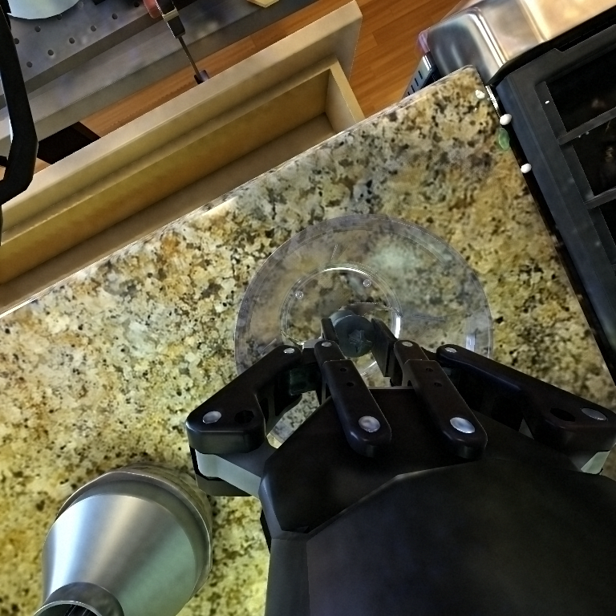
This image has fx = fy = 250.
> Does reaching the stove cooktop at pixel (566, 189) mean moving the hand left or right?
right
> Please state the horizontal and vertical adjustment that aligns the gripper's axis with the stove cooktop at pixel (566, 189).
0.189 metres to the right, 0.096 metres up
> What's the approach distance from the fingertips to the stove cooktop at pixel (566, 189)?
approx. 0.076 metres
